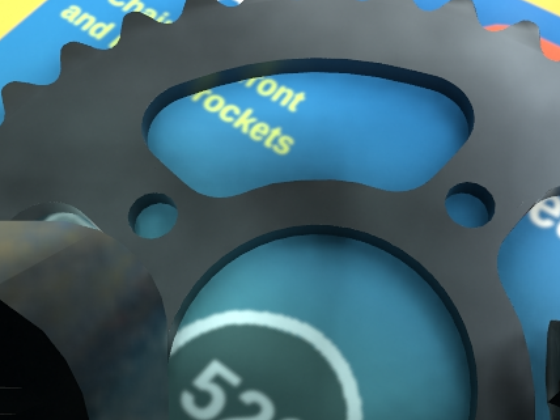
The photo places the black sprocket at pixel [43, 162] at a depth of 5.6in.
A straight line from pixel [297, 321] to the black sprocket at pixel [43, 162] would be 2.5in long.
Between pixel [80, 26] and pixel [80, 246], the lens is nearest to pixel [80, 246].
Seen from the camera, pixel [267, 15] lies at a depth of 6.1in.
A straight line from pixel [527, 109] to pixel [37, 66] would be 4.5in long.
